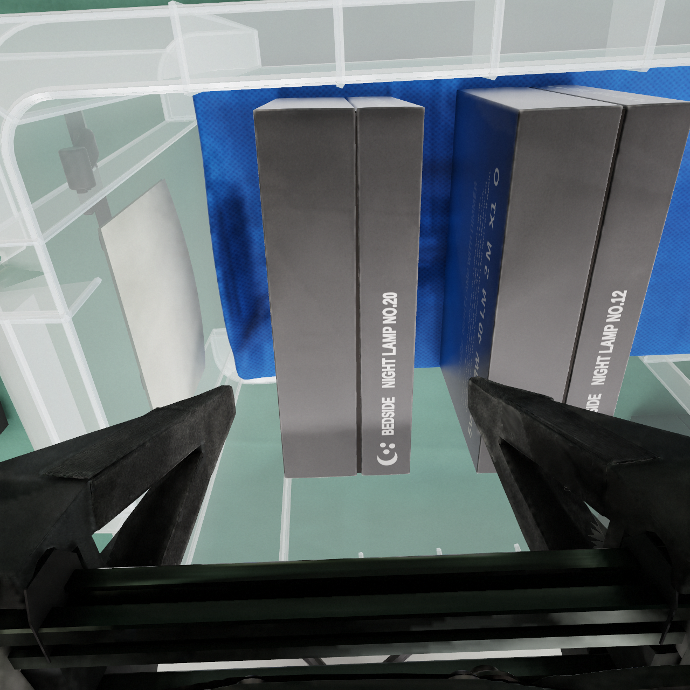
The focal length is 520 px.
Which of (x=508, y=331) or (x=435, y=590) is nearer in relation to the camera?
(x=435, y=590)

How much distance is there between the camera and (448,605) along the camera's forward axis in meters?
0.079

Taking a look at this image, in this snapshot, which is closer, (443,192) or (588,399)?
(588,399)

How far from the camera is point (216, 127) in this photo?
0.777 feet

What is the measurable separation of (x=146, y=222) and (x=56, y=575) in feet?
0.400

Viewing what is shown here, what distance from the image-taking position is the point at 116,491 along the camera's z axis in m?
0.099

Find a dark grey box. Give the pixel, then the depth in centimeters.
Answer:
(324, 132), 15.7 centimeters

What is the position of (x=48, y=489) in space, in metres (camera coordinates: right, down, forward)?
(-0.051, 0.025, 0.089)

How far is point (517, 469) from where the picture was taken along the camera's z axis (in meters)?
0.136

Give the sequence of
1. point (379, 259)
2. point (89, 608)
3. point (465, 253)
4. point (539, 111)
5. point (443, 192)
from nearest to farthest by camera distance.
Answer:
1. point (89, 608)
2. point (539, 111)
3. point (379, 259)
4. point (465, 253)
5. point (443, 192)

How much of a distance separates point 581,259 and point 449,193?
0.302ft

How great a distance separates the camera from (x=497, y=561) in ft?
0.279

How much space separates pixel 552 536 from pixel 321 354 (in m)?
0.099

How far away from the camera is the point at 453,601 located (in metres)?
0.080

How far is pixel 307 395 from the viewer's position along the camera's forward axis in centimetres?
20.0

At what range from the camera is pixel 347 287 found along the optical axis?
18.0 centimetres

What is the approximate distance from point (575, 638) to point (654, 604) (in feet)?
0.042

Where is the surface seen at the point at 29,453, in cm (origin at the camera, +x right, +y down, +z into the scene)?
(-6.2, 2.2, 10.4)
